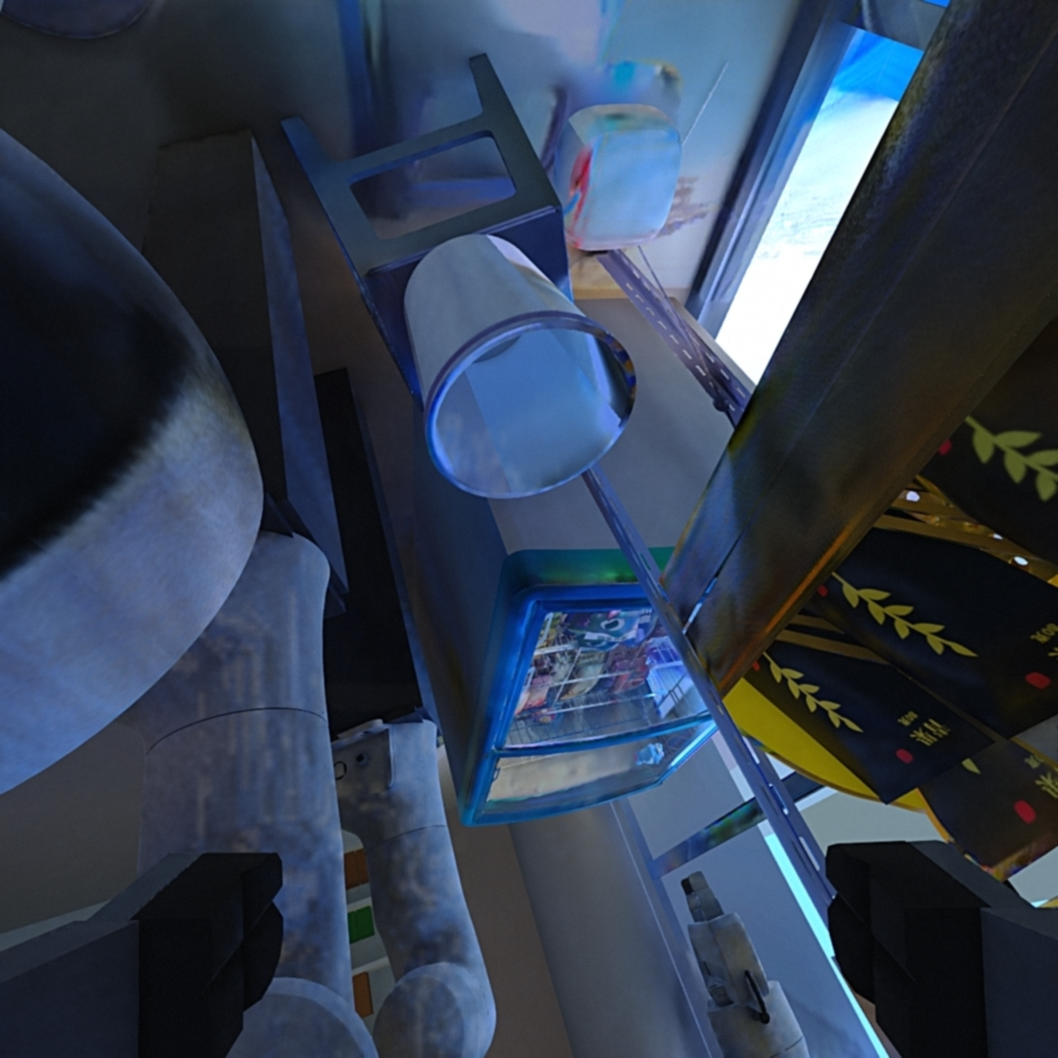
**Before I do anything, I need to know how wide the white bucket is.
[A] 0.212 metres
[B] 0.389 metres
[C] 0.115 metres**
A

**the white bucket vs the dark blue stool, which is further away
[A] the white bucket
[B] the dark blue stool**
A

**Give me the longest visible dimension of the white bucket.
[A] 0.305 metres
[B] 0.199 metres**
A

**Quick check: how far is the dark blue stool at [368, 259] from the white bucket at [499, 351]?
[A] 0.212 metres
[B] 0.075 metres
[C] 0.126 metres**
A

